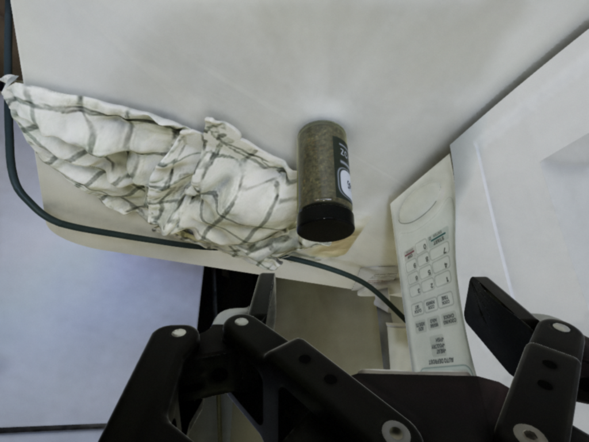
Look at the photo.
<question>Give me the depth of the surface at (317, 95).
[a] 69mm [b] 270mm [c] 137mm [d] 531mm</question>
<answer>b</answer>
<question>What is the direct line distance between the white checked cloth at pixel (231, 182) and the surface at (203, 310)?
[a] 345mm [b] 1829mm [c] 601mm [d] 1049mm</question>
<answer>b</answer>
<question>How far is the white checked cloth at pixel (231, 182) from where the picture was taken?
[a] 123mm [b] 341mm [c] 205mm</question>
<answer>b</answer>
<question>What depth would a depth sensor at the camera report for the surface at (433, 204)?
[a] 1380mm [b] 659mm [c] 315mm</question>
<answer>c</answer>
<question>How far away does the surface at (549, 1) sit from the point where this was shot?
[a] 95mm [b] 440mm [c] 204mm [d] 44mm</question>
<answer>c</answer>
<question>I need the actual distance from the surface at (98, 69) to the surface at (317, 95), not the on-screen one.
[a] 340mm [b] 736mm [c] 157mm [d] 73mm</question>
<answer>c</answer>
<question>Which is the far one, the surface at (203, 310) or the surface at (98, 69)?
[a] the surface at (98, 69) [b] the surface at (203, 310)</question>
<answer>b</answer>
